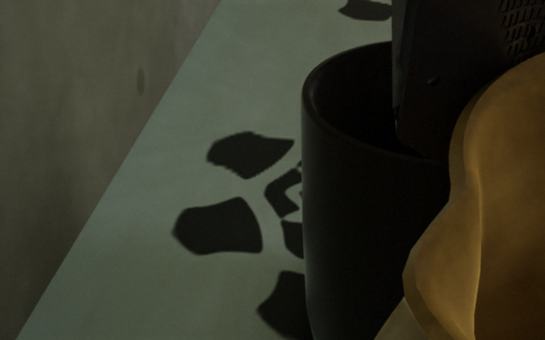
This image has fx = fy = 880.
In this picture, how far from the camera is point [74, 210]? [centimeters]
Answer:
30 centimeters
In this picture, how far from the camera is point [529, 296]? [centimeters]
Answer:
17 centimeters
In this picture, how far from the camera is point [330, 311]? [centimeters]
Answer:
23 centimeters
